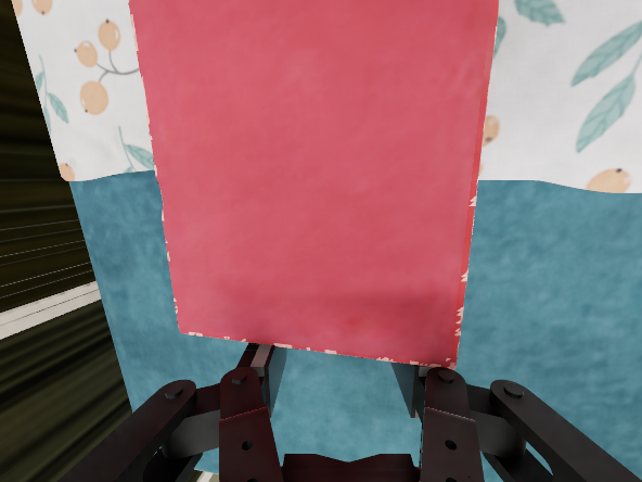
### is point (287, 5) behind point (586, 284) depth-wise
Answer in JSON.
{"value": false}

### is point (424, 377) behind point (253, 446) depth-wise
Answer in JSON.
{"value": true}

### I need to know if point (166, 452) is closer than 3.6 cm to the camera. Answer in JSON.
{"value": false}

